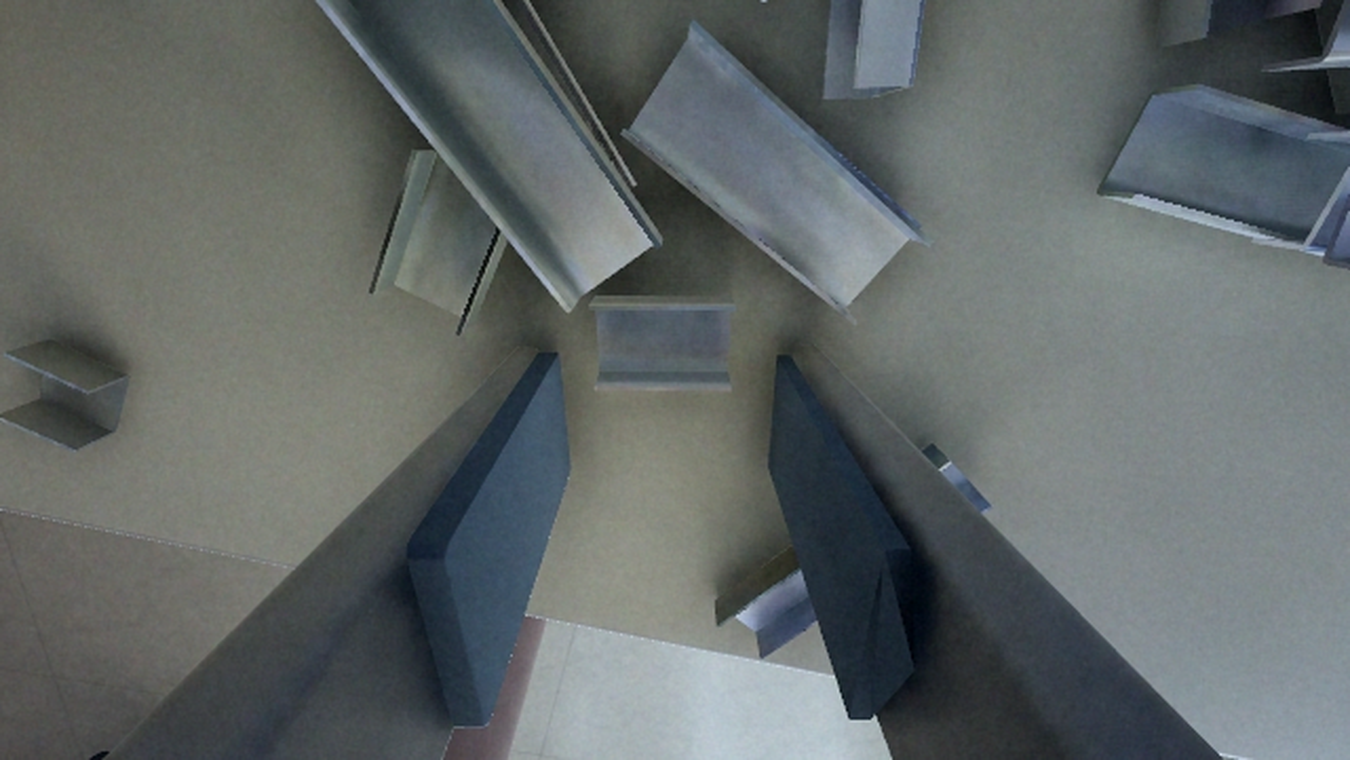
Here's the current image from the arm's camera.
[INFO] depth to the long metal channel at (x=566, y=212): 2 inches
